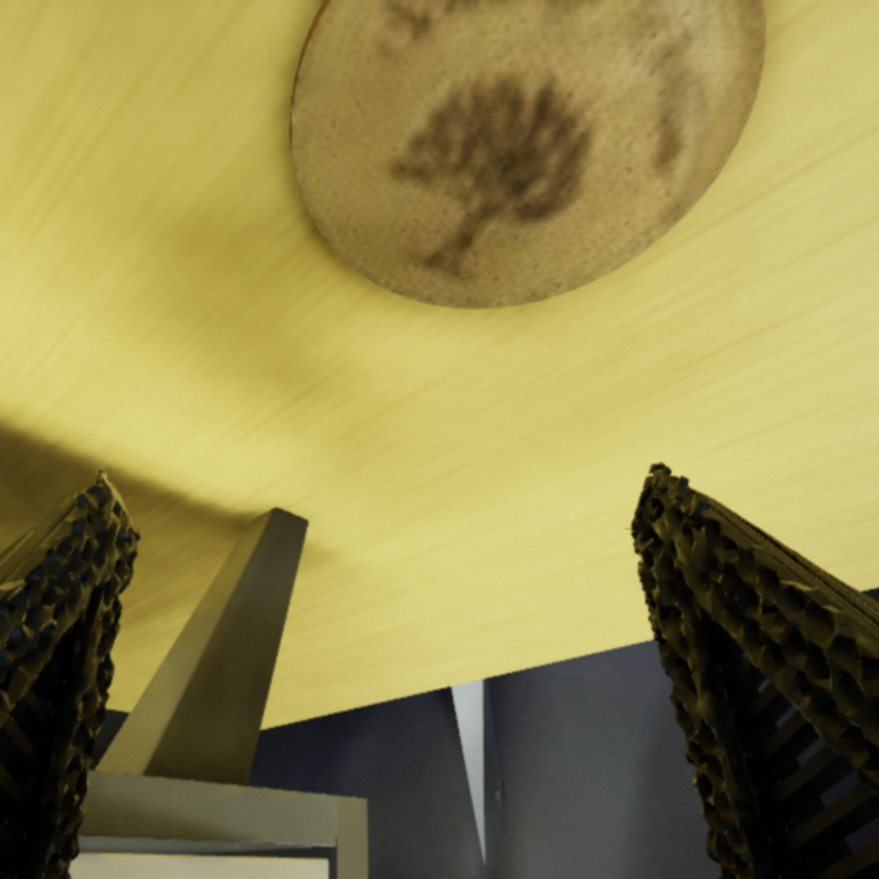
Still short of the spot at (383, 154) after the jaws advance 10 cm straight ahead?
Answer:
No
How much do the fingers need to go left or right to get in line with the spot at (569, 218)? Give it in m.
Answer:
0.050 m to the right, roughly.
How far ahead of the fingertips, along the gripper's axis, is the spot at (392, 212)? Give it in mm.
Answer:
The spot at (392, 212): 83 mm.
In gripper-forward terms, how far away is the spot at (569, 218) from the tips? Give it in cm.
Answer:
The spot at (569, 218) is 8.3 cm ahead.
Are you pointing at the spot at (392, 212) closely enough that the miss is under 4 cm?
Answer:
Yes
